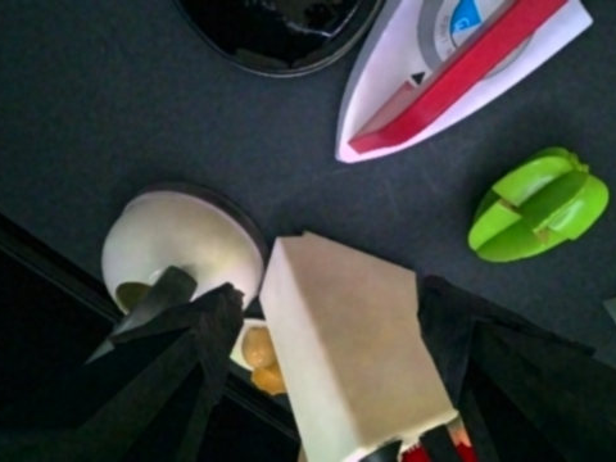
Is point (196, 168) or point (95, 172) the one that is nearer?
point (196, 168)

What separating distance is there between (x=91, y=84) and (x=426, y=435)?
0.290 m

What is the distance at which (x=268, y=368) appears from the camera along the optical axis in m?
0.321

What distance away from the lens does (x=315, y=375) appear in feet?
0.572

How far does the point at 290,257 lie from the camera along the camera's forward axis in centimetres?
21.2

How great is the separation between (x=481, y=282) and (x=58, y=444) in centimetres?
25.9

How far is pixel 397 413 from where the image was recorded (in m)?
0.152

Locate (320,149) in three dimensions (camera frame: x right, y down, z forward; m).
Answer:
(0.009, -0.053, 0.204)

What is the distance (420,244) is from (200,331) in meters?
0.193

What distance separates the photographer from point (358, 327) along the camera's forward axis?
18.4 centimetres

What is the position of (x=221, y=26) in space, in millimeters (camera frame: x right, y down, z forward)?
(-44, -105, 163)

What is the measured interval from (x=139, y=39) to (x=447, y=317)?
22.1cm

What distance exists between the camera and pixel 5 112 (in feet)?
0.800

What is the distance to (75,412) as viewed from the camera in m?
0.044

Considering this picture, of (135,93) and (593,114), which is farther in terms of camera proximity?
(135,93)

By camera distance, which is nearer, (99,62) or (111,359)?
(111,359)

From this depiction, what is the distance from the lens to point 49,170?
0.881ft
